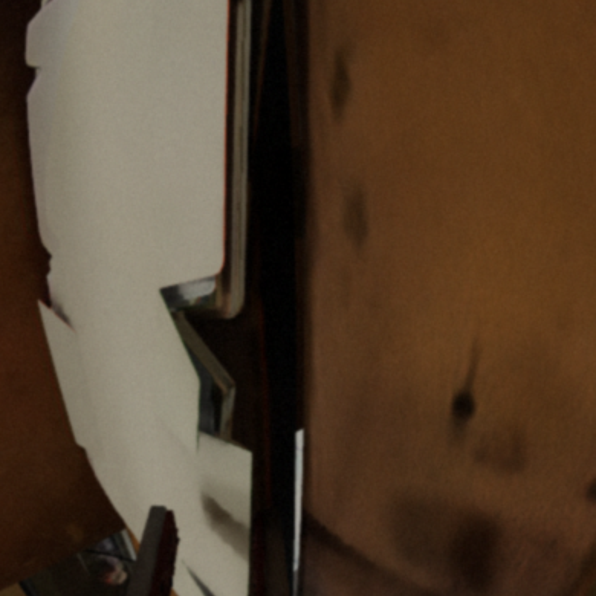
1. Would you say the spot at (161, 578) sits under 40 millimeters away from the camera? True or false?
False
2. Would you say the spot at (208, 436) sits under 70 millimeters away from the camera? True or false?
False
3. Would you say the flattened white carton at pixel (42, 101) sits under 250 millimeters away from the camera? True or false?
True
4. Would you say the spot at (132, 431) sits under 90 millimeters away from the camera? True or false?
False
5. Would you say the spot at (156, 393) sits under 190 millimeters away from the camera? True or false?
True
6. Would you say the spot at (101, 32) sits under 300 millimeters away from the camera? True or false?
True
